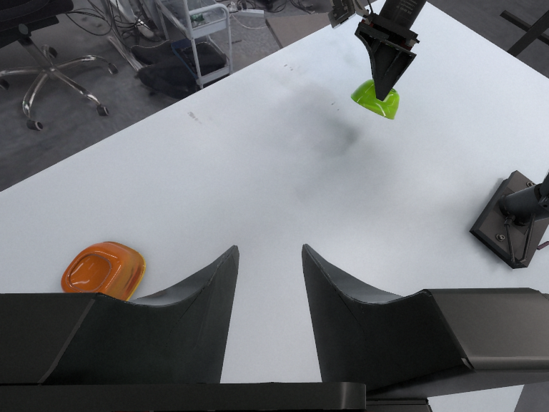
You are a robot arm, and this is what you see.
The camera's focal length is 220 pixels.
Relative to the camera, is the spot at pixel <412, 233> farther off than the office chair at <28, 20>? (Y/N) N
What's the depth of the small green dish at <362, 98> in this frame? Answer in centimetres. I'd say 41.1 cm.
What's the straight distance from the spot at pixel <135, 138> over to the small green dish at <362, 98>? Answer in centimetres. Close to 44.6 cm.
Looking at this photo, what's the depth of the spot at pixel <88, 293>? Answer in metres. Roughly 0.035 m.
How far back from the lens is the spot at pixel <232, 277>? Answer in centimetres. 12.8 cm from the camera.
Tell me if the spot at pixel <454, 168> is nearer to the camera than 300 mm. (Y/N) N
